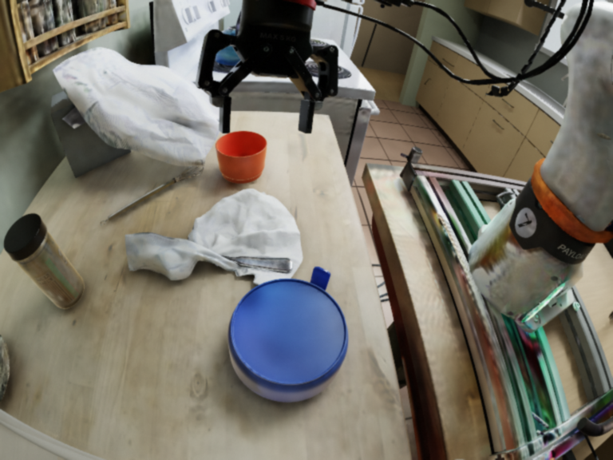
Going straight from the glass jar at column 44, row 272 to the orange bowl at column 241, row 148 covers 32.8 centimeters.
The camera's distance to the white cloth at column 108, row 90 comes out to 32.3 centimeters.
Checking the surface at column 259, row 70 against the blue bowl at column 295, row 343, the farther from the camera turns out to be the surface at column 259, row 70.
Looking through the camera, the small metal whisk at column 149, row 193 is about 36.4 centimeters away.
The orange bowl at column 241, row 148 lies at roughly 43.7 centimeters from the camera.
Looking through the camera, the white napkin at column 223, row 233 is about 34.0 centimeters away.
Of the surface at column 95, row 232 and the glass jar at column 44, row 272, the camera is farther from the surface at column 95, row 232.
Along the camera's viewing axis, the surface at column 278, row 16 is 21.5 centimeters out.
